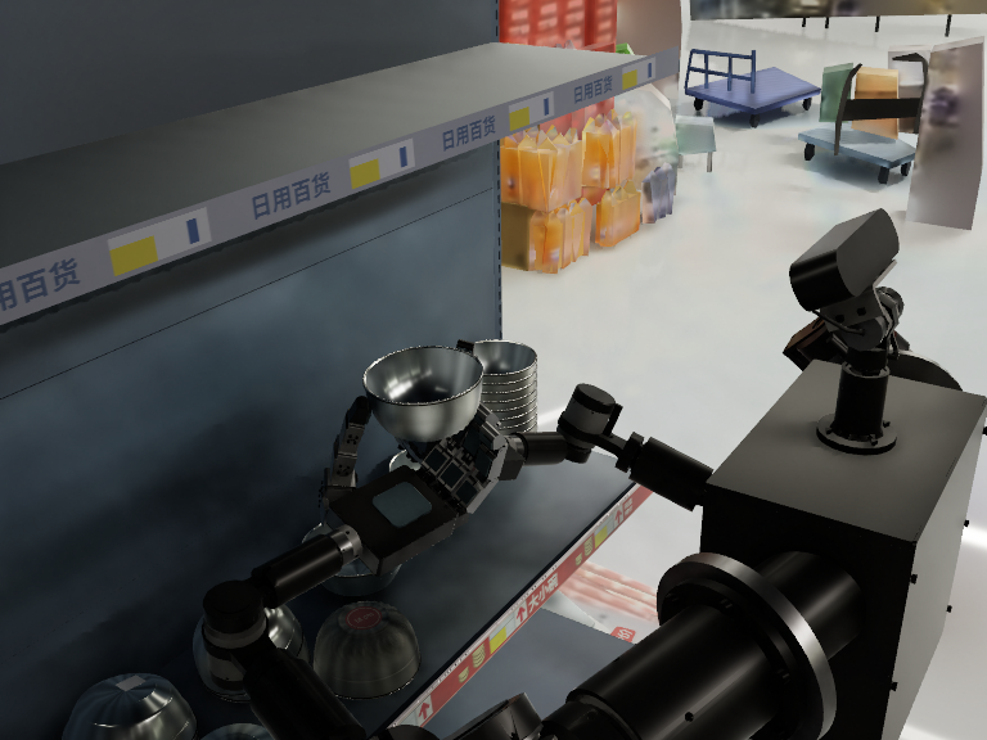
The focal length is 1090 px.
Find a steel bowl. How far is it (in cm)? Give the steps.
Location: (438, 395)
Edge pixels: (366, 393), (480, 393)
Apparent size = 480 − 366 = 114 px
True size ≈ 13.0 cm
Depth = focal length × true size / apparent size = 1090 × 13.0 / 114 = 124.3 cm
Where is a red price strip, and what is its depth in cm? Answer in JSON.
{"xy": [422, 707], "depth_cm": 138.0}
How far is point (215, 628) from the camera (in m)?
1.160
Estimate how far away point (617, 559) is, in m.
3.187
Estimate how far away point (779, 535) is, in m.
0.886
